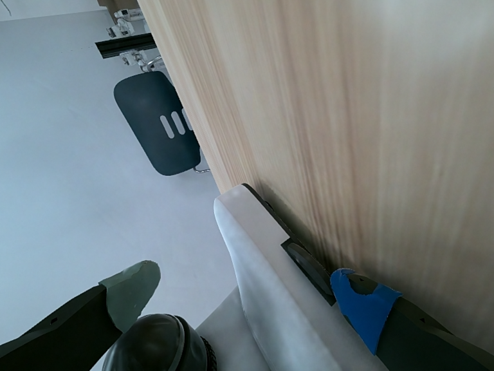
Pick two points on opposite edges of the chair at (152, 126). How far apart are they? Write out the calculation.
Real span ~ 23.5 cm
Edges: (135, 134), (182, 114)
Span in the image = sqrt((182 - 135)**2 + (134 - 114)**2) = 51 px
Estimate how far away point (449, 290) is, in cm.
7.1
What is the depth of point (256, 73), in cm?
10.3
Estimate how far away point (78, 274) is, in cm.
78.7
